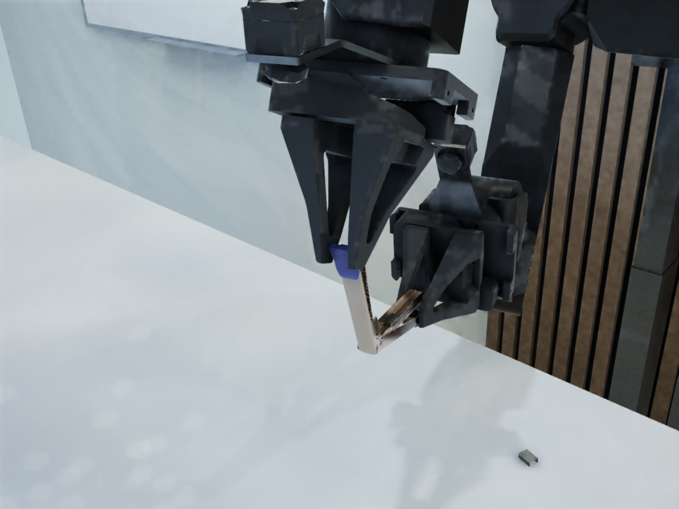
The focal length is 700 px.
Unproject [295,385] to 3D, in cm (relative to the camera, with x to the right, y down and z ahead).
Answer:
(-4.2, 12.3, 65.6)

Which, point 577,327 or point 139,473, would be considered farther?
point 577,327

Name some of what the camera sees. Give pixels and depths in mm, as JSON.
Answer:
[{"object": "stapler", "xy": [376, 333], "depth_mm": 426}]

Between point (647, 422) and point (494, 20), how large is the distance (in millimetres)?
1521

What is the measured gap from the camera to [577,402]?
618 millimetres

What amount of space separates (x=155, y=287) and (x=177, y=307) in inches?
2.38

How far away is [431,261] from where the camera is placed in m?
0.56

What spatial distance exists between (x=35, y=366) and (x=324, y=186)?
47.2 cm

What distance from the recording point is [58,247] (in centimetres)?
94.1

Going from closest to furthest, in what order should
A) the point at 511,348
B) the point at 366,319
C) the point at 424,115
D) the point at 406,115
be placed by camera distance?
the point at 406,115, the point at 424,115, the point at 366,319, the point at 511,348

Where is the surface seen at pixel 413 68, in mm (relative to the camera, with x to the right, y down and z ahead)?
(34, -86, 323)

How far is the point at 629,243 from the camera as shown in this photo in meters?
1.84

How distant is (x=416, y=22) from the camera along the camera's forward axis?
1.070 ft

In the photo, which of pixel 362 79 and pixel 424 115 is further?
pixel 424 115

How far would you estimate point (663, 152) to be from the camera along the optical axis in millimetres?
950

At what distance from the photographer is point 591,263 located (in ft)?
6.29

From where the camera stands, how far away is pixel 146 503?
53.4 centimetres

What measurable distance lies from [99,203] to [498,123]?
603 mm
